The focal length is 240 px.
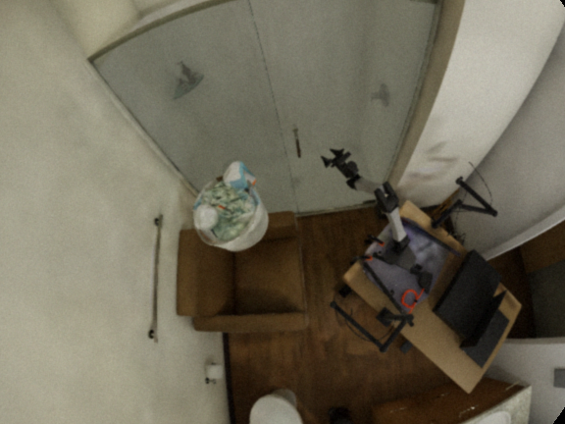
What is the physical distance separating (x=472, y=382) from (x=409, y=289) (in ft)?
2.665

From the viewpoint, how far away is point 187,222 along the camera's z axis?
5.399ft

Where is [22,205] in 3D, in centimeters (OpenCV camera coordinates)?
(-79.3, -1.4, 43.5)

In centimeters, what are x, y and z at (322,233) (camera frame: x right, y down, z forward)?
(37.5, 19.9, 227.3)

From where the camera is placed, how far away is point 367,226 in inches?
87.94

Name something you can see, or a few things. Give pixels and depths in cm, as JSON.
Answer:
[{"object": "green patterned cloth", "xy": [237, 211], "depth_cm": 130.1}, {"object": "white laundry basket", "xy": [249, 238], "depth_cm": 140.9}, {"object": "laptop", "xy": [484, 348], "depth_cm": 96.7}]

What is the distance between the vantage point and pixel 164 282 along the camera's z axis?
122.7 centimetres

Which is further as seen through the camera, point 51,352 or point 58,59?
point 58,59

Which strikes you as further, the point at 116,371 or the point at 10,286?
the point at 116,371

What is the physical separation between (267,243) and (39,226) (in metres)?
1.472

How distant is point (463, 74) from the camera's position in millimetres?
754

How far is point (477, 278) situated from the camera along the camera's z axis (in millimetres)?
1099

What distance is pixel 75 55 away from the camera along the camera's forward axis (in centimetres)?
60.2

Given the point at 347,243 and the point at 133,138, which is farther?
the point at 347,243

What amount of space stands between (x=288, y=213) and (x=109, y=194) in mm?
1087

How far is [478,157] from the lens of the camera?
4.464ft

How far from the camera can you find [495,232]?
1.329 meters

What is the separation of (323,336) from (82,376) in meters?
1.802
